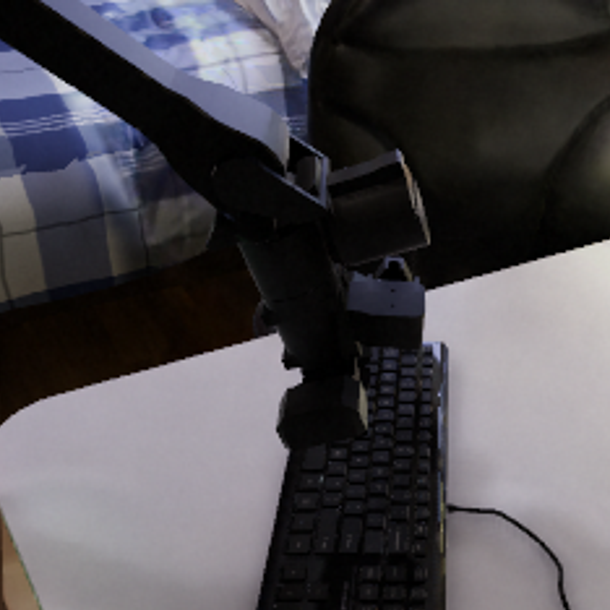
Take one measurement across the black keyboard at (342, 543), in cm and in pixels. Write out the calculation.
True span ≈ 13.9 cm
Endpoints: (271, 541), (445, 548)
Span in pixels = √((445 - 271)² + (548 - 541)²) = 174 px
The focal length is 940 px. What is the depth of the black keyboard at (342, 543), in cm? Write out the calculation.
Distance = focal length × true span / span in pixels = 940 × 13.9 / 174 = 75.1 cm
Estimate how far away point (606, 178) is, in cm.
130.3
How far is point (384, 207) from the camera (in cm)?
62.9
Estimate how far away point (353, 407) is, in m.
0.653
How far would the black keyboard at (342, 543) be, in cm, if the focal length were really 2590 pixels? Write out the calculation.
Distance = focal length × true span / span in pixels = 2590 × 13.9 / 174 = 206.9 cm
